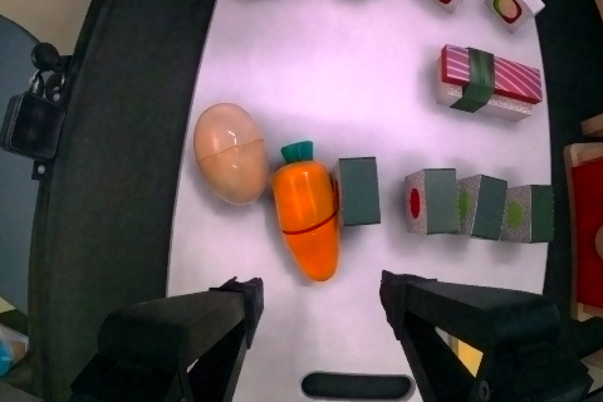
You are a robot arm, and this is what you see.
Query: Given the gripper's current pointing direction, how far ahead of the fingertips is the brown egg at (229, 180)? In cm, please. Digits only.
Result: 5
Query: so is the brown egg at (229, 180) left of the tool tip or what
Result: Yes.
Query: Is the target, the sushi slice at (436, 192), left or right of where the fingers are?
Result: right
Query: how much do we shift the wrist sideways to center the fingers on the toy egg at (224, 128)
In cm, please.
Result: left: 5
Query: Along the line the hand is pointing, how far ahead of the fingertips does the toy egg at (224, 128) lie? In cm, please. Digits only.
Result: 6
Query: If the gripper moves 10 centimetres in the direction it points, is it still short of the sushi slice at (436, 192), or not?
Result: No.
